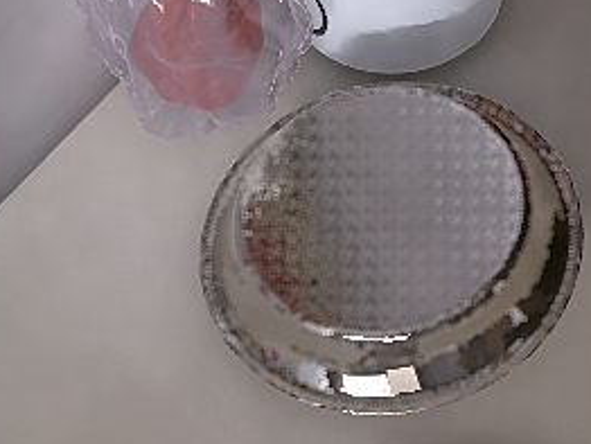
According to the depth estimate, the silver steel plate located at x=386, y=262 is 66.4 cm from the camera.
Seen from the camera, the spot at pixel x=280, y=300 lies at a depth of 66.3 cm.
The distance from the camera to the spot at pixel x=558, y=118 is 76.1 cm.
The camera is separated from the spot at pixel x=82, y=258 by 74.8 cm.
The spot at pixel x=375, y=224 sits 67.4 cm from the camera.
